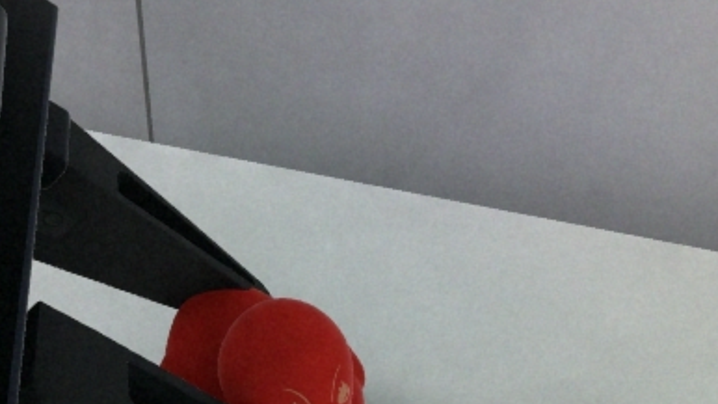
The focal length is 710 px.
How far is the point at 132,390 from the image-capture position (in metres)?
0.113

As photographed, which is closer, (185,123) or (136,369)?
(136,369)

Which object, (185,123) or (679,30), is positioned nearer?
(679,30)

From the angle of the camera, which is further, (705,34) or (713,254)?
(713,254)

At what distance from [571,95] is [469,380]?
129mm

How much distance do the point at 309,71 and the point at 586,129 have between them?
0.121m

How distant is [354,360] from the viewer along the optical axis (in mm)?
158

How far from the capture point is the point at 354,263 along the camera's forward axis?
0.291 m

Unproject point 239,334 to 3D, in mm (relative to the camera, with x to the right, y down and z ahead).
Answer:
(-23, 25, 131)

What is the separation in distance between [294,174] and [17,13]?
0.697 ft

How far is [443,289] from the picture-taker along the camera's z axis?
0.285 metres

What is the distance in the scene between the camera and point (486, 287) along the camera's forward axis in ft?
0.948

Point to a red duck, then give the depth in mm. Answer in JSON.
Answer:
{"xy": [250, 356], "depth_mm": 127}

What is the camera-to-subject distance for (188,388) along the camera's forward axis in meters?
0.118

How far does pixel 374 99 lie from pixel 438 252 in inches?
2.90

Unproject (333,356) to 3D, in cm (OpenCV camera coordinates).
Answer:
(-0.5, 2.8, 13.0)

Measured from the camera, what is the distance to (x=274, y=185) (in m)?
0.325

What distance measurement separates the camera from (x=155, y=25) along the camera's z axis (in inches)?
12.21
